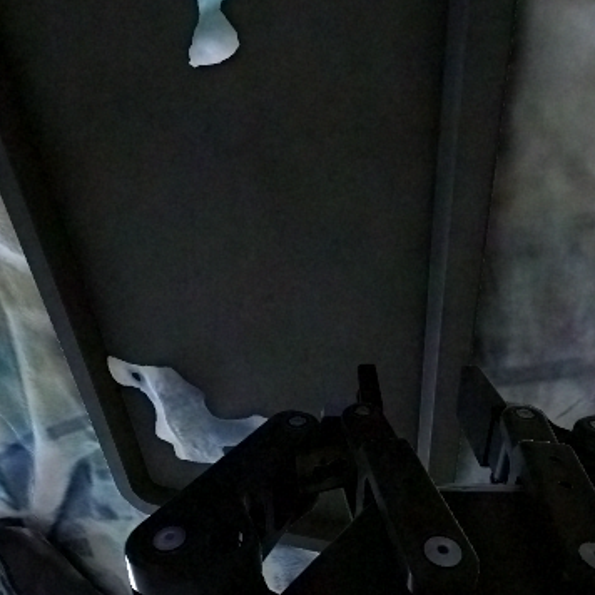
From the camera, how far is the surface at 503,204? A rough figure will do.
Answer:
0.20 m
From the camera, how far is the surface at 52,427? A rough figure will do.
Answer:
0.36 m
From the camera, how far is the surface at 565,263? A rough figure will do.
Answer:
0.19 m
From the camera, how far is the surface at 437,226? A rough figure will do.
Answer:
0.20 m
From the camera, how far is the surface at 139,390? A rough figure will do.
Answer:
0.30 m
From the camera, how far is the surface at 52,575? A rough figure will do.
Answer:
0.40 m
